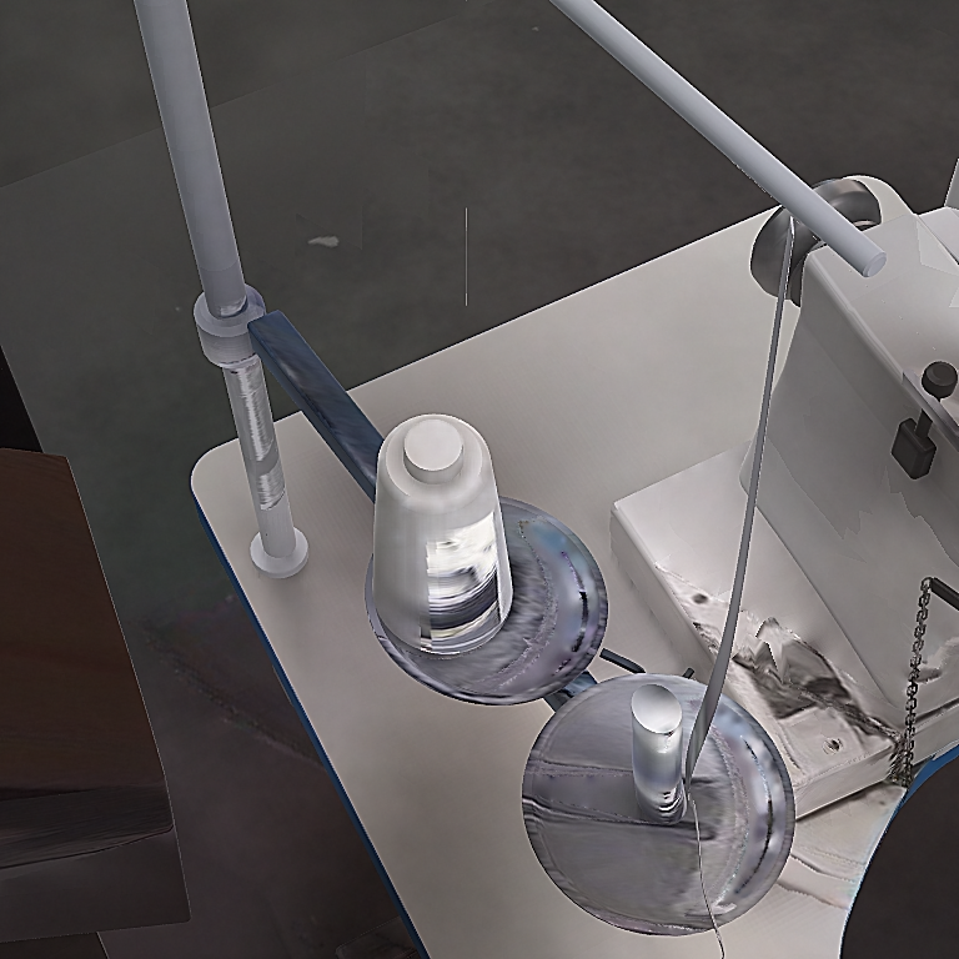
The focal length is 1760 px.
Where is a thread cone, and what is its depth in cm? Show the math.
Pixel: (446, 500)
Edges: (373, 534), (504, 534)
Span in the image = 504 - 373 = 131 px
Real span ≈ 5.9 cm
Distance = focal length * real span / span in the image = 1760 * 5.9 / 131 = 79.3 cm
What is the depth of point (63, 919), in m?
1.22
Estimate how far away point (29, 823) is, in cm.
109.4
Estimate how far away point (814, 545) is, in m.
1.10
